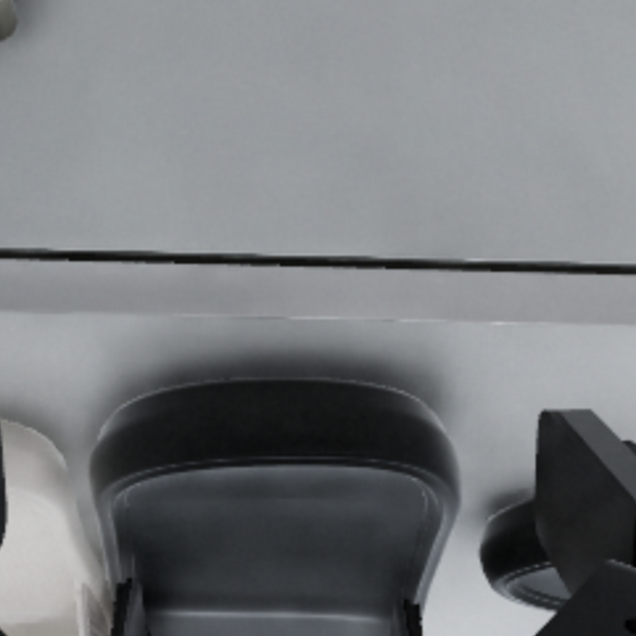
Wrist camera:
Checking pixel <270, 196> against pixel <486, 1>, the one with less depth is pixel <270, 196>.
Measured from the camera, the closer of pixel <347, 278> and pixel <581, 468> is pixel <581, 468>.
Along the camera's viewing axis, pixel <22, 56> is 189 millimeters out.
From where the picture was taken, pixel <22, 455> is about 184 millimeters away.
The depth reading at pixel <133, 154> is 179 millimeters.
